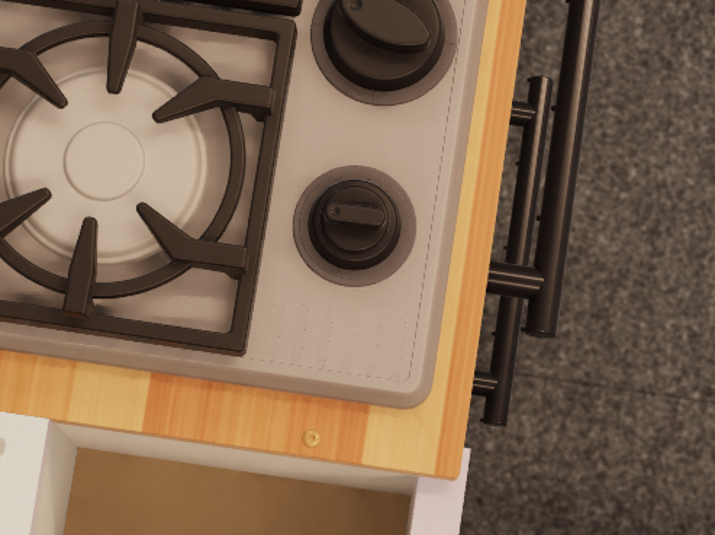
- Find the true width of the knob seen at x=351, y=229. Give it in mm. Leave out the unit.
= 36
